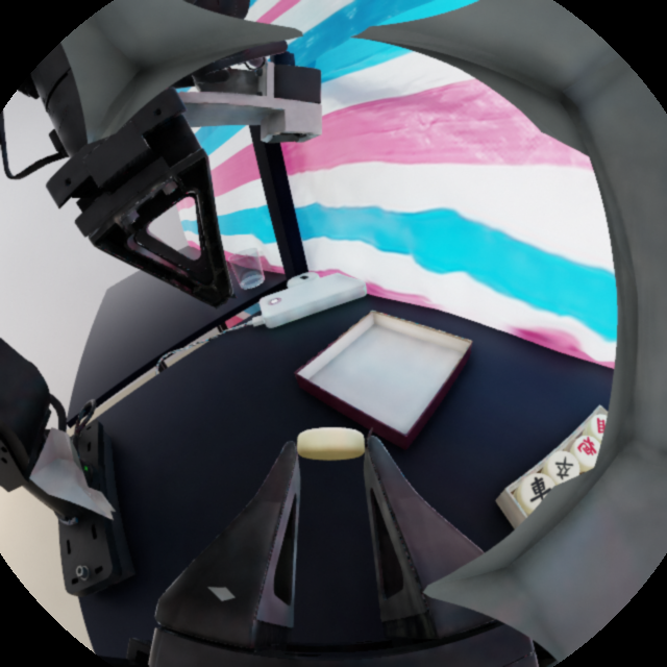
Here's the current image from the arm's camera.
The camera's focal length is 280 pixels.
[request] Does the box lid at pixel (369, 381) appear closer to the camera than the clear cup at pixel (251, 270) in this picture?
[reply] yes
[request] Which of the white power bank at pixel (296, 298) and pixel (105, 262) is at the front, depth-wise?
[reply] white power bank at pixel (296, 298)
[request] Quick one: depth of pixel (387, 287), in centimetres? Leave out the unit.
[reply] 36.2
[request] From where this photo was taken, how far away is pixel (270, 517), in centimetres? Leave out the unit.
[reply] 5.6
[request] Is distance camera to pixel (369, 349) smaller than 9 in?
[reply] no
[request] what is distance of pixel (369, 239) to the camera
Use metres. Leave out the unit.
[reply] 0.334
